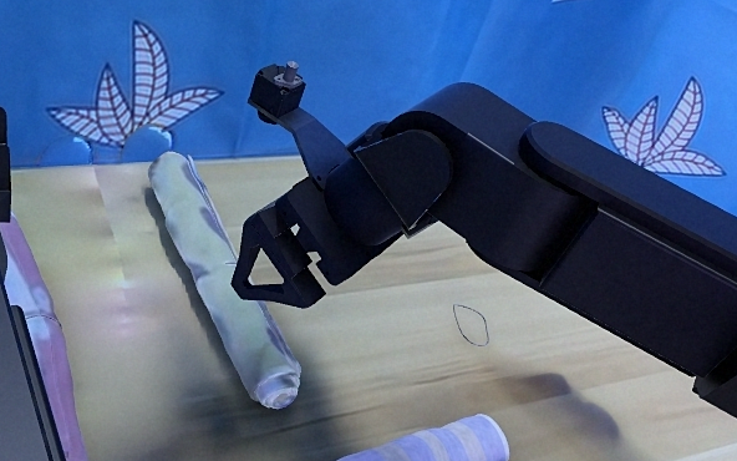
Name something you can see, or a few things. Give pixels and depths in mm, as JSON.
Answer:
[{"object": "green patterned rolled towel", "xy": [243, 329], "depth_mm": 633}]

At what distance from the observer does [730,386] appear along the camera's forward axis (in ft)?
1.471

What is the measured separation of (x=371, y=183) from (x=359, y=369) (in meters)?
0.240

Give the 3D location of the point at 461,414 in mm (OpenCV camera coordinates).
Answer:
(76, 151, 687)

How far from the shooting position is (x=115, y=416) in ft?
1.912

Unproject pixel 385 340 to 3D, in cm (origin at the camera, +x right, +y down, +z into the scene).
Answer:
(1.4, 9.5, 71.8)

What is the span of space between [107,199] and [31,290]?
154mm

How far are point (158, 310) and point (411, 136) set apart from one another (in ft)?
1.003

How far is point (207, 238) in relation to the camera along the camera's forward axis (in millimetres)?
687

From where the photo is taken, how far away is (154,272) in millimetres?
689

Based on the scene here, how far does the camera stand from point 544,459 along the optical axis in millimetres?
682

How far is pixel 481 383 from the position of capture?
718mm

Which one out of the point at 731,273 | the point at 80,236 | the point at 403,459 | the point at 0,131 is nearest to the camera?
the point at 731,273

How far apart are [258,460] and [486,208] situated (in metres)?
0.267

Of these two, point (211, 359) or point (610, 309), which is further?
point (211, 359)

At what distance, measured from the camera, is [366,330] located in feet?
2.359

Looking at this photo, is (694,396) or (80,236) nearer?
(80,236)

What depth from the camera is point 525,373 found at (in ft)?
2.440
